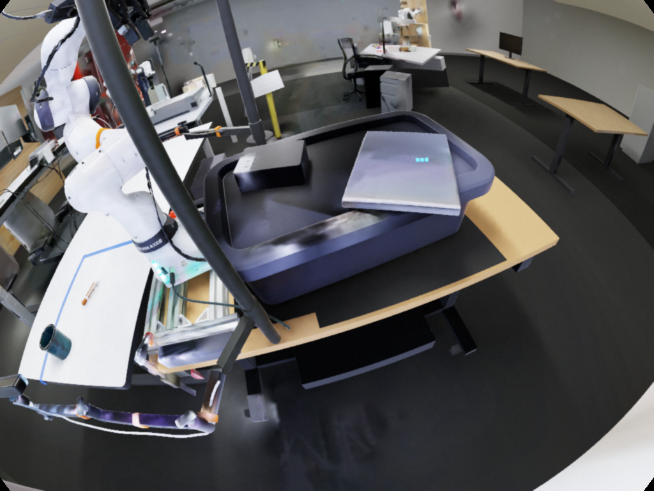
<question>Estimate the distance between the camera and the dark teal mug at <55, 339>. In cm, please.</question>
<answer>55.6</answer>
<question>How far away does the spot at <208, 125> sit from the point where this was shot, in cm?</question>
<answer>177.7</answer>
<question>Taking depth into account, what's the distance between the dark teal mug at <55, 339> and the spot at <257, 254>, in cm?</question>
<answer>84.0</answer>
<question>Tell me if the spot at <115, 133> is beyond 30 centimetres from the camera. (yes/no)</question>
<answer>Yes</answer>
